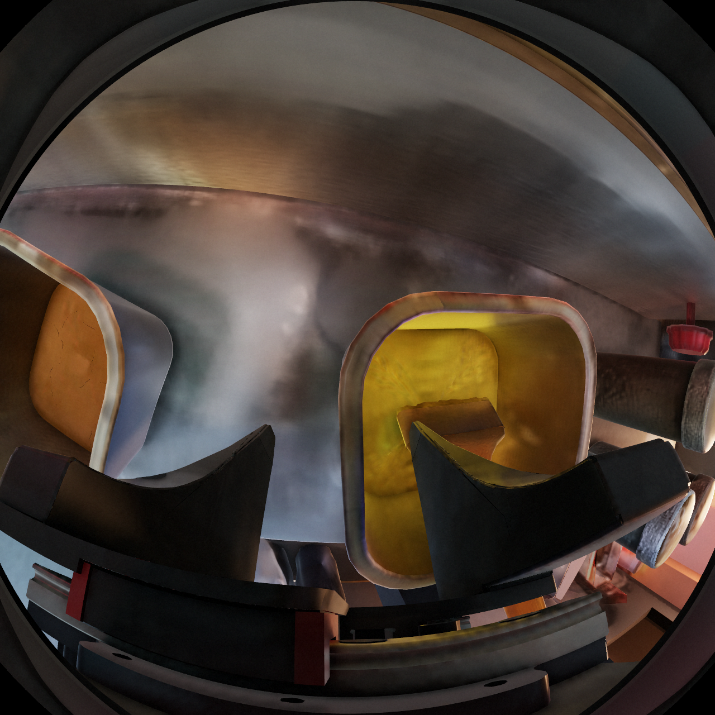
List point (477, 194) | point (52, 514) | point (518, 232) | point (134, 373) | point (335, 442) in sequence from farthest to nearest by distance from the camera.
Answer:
point (335, 442) > point (518, 232) > point (477, 194) > point (134, 373) > point (52, 514)

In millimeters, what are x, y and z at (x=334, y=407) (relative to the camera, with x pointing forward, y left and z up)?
(218, 16, -34)

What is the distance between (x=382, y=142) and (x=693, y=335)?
0.911 ft

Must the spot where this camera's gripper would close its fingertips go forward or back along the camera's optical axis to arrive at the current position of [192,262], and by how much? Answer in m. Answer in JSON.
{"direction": "forward", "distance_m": 0.049}

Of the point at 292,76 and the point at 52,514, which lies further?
the point at 292,76

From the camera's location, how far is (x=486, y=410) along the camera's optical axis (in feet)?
0.64

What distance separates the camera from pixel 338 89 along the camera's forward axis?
0.273 ft

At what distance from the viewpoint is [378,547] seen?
13.8 cm

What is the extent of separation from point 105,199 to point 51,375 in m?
0.13

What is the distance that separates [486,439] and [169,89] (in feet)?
0.76

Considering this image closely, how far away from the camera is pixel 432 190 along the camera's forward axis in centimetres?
15.0

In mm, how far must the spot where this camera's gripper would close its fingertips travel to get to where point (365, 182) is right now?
122

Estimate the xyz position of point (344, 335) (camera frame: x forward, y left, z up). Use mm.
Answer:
(216, 8, 14)

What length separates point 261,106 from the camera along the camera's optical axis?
0.10m

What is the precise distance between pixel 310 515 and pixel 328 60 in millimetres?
260

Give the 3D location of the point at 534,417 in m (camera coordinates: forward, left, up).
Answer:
(0.173, -0.107, -0.036)

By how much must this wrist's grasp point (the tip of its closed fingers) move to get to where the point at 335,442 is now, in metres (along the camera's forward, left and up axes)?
(0.080, 0.007, -0.031)

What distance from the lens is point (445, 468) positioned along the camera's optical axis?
9.4 centimetres

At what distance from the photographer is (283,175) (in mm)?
155

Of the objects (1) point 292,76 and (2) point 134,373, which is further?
(2) point 134,373

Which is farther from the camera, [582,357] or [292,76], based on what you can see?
[582,357]

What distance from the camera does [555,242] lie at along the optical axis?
0.17m

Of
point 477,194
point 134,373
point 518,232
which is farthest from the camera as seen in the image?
point 518,232

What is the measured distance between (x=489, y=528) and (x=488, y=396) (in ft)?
0.52

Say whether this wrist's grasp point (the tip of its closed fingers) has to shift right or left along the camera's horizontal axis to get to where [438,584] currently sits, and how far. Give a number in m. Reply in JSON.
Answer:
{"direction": "right", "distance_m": 0.038}

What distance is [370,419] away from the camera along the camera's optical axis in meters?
0.19

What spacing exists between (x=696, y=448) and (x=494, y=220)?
0.20 m
